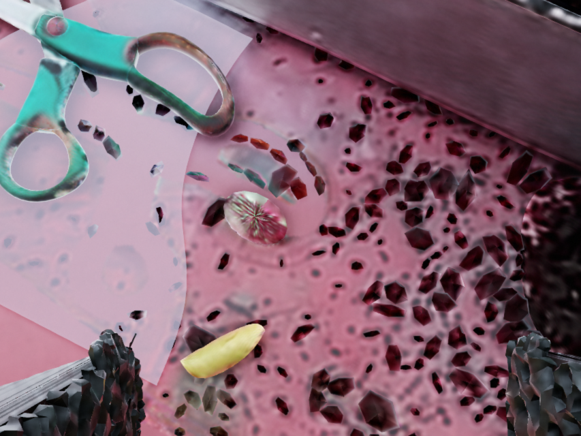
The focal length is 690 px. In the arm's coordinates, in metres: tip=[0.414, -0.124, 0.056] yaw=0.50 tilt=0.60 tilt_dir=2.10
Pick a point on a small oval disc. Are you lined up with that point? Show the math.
Small oval disc: at (257, 212)
Where the gripper would land if lowered straight down: (276, 409)
Error right in the image ≈ -0.005 m
Error up in the image ≈ 0.069 m
Image right, in the arm's axes = (cos(yaw), sin(yaw)) = (cos(0.50), sin(0.50)) = (0.878, 0.479)
Image up, in the arm's axes = (-sin(yaw), cos(yaw)) = (-0.479, 0.878)
Move = error right × image right + error up × image up = -0.005 × (0.878, 0.479) + 0.069 × (-0.479, 0.878) = (-0.037, 0.058) m
Target = tip + move = (0.414, -0.124) + (-0.037, 0.058) = (0.377, -0.066) m
Distance to move = √((-0.037)² + 0.058²) = 0.069 m
Lined up (within 0.02 m)? 0.069 ≥ 0.02, so no
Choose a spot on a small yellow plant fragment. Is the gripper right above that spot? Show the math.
Small yellow plant fragment: at (231, 354)
Where the gripper would land if lowered straight down: (276, 409)
Error right in the image ≈ -0.014 m
Error up in the image ≈ 0.018 m
Image right, in the arm's axes = (cos(yaw), sin(yaw)) = (cos(0.50), sin(0.50)) = (0.878, 0.479)
Image up, in the arm's axes = (-sin(yaw), cos(yaw)) = (-0.479, 0.878)
Move = error right × image right + error up × image up = -0.014 × (0.878, 0.479) + 0.018 × (-0.479, 0.878) = (-0.021, 0.009) m
Target = tip + move = (0.414, -0.124) + (-0.021, 0.009) = (0.393, -0.115) m
Distance to move = √((-0.021)² + 0.009²) = 0.023 m
Lined up (within 0.02 m)? 0.023 ≥ 0.02, so no
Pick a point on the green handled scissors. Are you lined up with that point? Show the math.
Green handled scissors: at (61, 71)
Where the gripper would land if lowered straight down: (276, 409)
Error right in the image ≈ -0.079 m
Error up in the image ≈ 0.124 m
Image right, in the arm's axes = (cos(yaw), sin(yaw)) = (cos(0.50), sin(0.50)) = (0.878, 0.479)
Image up, in the arm's axes = (-sin(yaw), cos(yaw)) = (-0.479, 0.878)
Move = error right × image right + error up × image up = -0.079 × (0.878, 0.479) + 0.124 × (-0.479, 0.878) = (-0.129, 0.071) m
Target = tip + move = (0.414, -0.124) + (-0.129, 0.071) = (0.285, -0.053) m
Distance to move = √((-0.129)² + 0.071²) = 0.147 m
Lined up (within 0.02 m)? 0.147 ≥ 0.02, so no
